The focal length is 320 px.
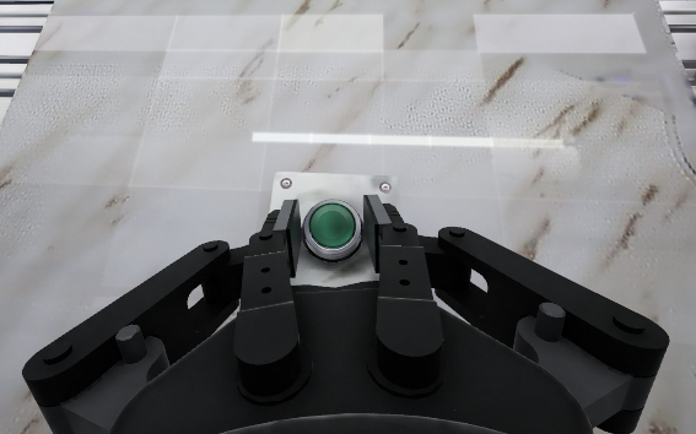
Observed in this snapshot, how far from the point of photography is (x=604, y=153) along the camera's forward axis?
265 millimetres

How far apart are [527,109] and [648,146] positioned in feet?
0.31

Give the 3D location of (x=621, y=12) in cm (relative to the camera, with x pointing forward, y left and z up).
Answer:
(30.6, -25.6, 19.5)

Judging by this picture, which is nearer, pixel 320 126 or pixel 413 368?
pixel 413 368

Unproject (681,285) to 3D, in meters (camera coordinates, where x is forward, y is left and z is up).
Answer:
(0.239, -0.227, -0.045)

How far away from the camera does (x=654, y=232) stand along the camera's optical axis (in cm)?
24.9

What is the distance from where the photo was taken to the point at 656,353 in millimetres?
67

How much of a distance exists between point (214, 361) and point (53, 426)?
0.04 m

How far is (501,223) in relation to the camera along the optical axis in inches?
9.75

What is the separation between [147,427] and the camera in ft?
0.17

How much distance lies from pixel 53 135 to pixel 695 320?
0.52 m

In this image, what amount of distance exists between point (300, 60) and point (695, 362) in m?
0.36

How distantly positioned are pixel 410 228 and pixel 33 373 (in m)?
0.10

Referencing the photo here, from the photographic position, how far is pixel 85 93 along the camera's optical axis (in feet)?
0.89

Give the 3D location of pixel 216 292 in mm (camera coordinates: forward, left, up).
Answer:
(107, 46, -26)

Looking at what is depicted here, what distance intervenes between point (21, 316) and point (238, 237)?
0.549 ft

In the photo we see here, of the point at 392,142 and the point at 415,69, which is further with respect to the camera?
the point at 415,69

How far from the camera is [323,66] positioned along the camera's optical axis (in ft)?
0.93

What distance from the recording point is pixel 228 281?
0.11 m

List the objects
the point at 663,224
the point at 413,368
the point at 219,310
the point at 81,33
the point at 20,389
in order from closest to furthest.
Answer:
1. the point at 413,368
2. the point at 219,310
3. the point at 20,389
4. the point at 663,224
5. the point at 81,33

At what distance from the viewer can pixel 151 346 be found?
7.7 cm

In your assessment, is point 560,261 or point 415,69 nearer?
point 560,261

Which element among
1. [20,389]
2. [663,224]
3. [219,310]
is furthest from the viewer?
[663,224]
